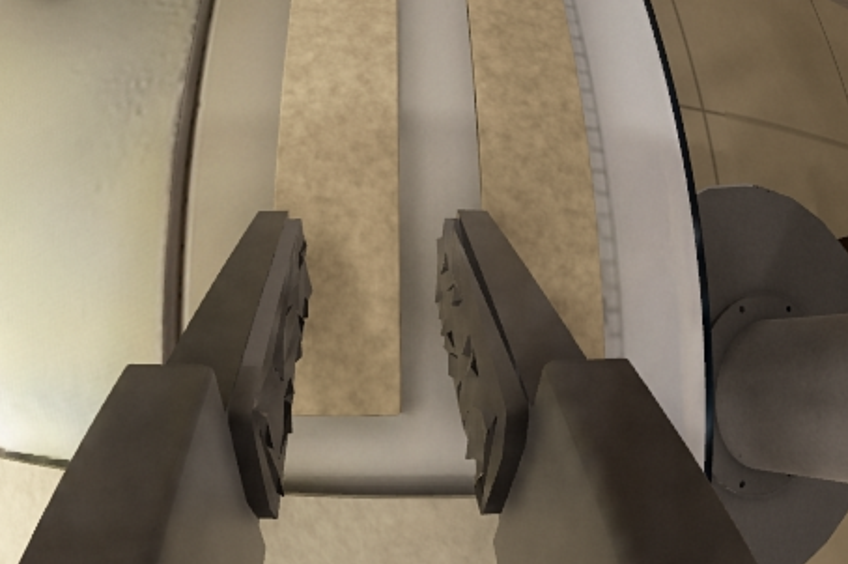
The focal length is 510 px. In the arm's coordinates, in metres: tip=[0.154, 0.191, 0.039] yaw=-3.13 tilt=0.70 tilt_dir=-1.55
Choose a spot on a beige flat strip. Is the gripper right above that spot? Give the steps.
Beige flat strip: pixel (331, 4)
Where the gripper would land: (372, 283)
Offset right in the image: about -0.009 m
Offset up in the image: about 0.063 m
Image right, in the arm's axes = (cos(yaw), sin(yaw)) = (cos(-3.13), sin(-3.13)) = (-1.000, -0.012)
Image up, in the arm's axes = (-sin(yaw), cos(yaw)) = (0.012, -1.000)
Move = offset right * image right + offset up * image up = -0.009 * (-1.000, -0.012) + 0.063 * (0.012, -1.000) = (0.010, -0.063) m
Target = tip + move = (0.154, 0.191) + (0.010, -0.063) = (0.164, 0.128) m
Length of the move = sqrt(0.010^2 + (-0.063)^2) = 0.064 m
Lined up (within 0.02 m)? 0.064 >= 0.02, so no
